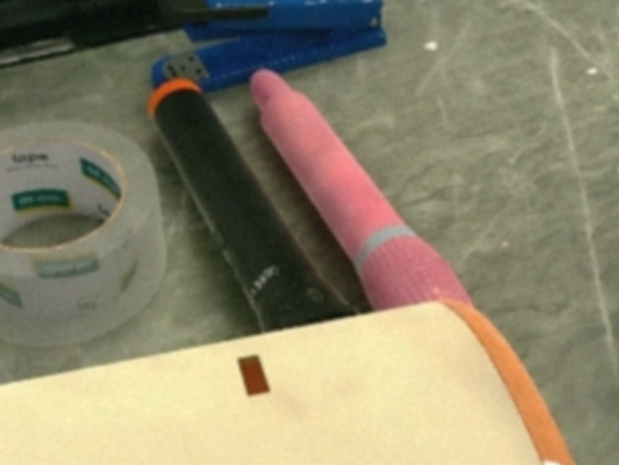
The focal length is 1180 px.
The photo places the black microphone located at (x=224, y=191) at a depth of 63.0 centimetres.
Looking through the camera, the pink microphone located at (x=382, y=246) is about 59.9 centimetres away.
The clear tape roll located at (x=3, y=200) has a depth from the camera of 64.5 centimetres.
The photo places pixel (x=226, y=108) at a depth of 73.4 centimetres.
Pixel (x=258, y=222) sits deeper in the scene than pixel (x=51, y=409), by 32.1 centimetres.
The actual distance between the clear tape roll located at (x=3, y=200) and pixel (x=421, y=409) is close to 42.0 centimetres.
